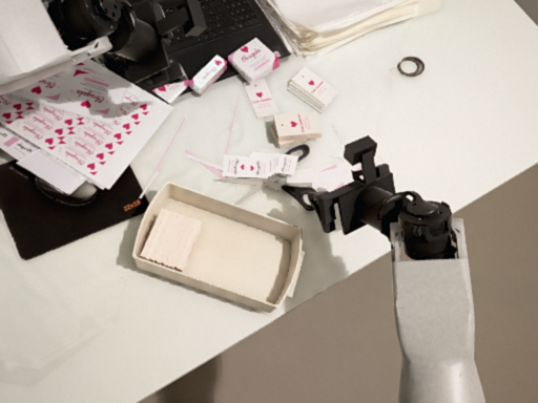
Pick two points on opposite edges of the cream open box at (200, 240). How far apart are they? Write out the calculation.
Actual size: about 27.2 cm
Edge pixels: (141, 220), (298, 274)
Apparent size = sqrt((298 - 141)^2 + (274 - 220)^2) = 166 px
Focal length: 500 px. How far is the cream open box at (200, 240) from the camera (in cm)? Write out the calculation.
Distance = focal length * actual size / apparent size = 500 * 27.2 / 166 = 81.9 cm
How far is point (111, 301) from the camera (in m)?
0.80
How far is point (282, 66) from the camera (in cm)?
106.0
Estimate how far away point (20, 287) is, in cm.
78.4
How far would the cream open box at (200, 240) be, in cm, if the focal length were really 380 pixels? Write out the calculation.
Distance = focal length * actual size / apparent size = 380 * 27.2 / 166 = 62.3 cm
